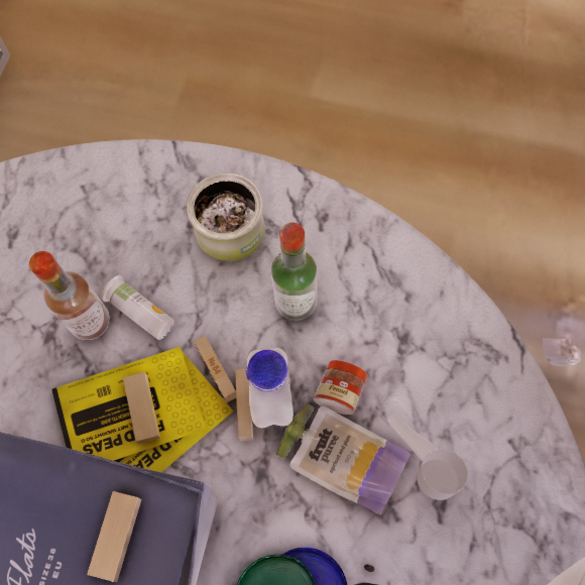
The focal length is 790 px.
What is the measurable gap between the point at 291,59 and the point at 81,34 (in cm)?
54.9

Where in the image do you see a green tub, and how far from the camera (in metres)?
[219, 190], 0.952 metres

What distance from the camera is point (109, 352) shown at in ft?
3.002

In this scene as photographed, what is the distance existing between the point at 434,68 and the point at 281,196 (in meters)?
1.116

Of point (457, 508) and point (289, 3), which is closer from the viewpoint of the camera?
point (457, 508)

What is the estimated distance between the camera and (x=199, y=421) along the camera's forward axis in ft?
2.876

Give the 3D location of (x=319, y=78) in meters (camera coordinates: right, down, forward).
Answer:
(0.065, -0.525, 1.951)

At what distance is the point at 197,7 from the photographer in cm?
204.5

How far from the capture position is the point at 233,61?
1978mm

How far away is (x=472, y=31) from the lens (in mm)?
1988

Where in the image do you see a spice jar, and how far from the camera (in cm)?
[345,386], 84.5 cm

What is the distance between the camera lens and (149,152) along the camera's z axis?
1.015m

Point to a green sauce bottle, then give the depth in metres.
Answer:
(284, 274), 0.829 metres

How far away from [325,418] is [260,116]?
1197 mm

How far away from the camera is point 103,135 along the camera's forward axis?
190.8 centimetres

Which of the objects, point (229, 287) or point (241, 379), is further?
point (229, 287)

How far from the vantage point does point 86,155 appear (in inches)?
40.00

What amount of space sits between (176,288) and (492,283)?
97.9 centimetres

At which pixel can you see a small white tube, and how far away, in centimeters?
(133, 311), 90.2 centimeters

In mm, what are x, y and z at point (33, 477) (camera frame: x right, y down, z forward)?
(-246, 176, 742)

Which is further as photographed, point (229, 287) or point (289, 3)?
point (289, 3)

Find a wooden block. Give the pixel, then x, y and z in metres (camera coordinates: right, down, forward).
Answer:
(143, 404), at (-0.165, 0.125, 0.870)

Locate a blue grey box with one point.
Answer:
[202,539]
